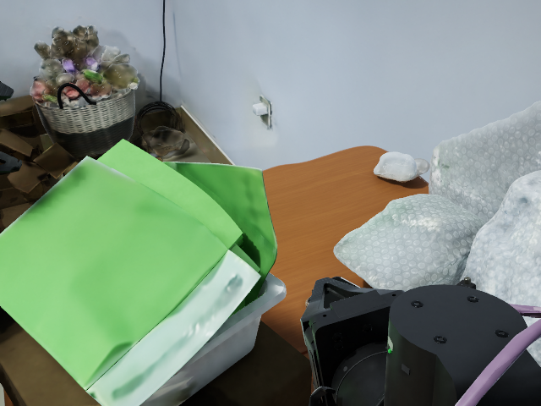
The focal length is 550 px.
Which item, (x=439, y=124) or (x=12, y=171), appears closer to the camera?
(x=12, y=171)

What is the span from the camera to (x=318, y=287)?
0.418 meters

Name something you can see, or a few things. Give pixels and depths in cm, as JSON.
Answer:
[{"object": "woven basket", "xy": [106, 131], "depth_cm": 236.7}, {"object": "green mailer bag", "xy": [136, 269], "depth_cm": 48.6}]

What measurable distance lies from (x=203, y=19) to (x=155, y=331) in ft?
6.527

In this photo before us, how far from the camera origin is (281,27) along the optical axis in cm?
164.6

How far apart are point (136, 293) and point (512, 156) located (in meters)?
0.514

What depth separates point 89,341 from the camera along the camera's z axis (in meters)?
0.440

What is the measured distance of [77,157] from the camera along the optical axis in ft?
7.901

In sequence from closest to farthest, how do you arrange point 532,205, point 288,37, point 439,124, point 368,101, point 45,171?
point 532,205, point 439,124, point 368,101, point 288,37, point 45,171

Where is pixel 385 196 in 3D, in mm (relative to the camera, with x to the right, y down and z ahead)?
(209, -12, 997)

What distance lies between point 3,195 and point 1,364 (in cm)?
177.1

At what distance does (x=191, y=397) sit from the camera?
0.511 meters

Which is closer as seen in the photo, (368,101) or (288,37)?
(368,101)

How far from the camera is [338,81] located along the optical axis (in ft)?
4.707

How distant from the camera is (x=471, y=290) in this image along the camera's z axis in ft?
0.843

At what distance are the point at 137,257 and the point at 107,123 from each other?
1.978 m

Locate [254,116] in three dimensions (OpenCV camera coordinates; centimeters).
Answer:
(-6.0, -31.8, 201.6)

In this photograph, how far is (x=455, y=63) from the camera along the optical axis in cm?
104.5
